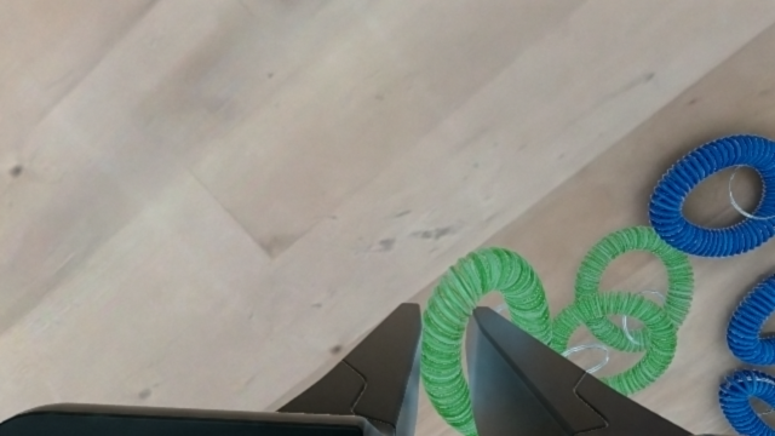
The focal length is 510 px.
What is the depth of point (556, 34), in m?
0.177
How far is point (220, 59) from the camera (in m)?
0.181
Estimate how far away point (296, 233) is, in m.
0.197
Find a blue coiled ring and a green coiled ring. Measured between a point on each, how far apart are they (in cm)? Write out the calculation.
Blue coiled ring: pixel (744, 235), depth: about 18.4 cm
Green coiled ring: pixel (661, 334), depth: about 18.7 cm
Gap across the image: about 4.6 cm
Depth gap = 18.7 - 18.4 = 0.3 cm
Total distance = sqrt(gap across the image^2 + depth gap^2) = sqrt(4.6^2 + 0.3^2) = 4.6 cm
